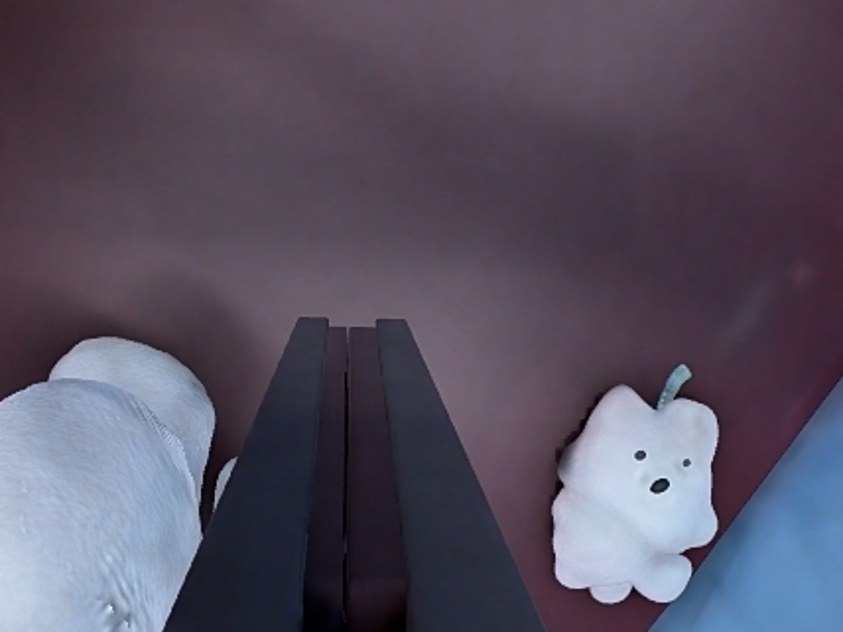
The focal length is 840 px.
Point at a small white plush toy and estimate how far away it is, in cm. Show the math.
Location: (660, 459)
Opposite edges: (632, 586), (636, 393)
Size in the image = √((636 − 632)² + (586 − 393)²) = 193 px
Physical size ≈ 6.7 cm
Distance from the camera = focal length × physical size / size in the image = 840 × 6.7 / 193 = 29.2 cm
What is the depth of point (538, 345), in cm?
29.9
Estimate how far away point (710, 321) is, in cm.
29.6
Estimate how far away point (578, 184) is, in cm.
29.0
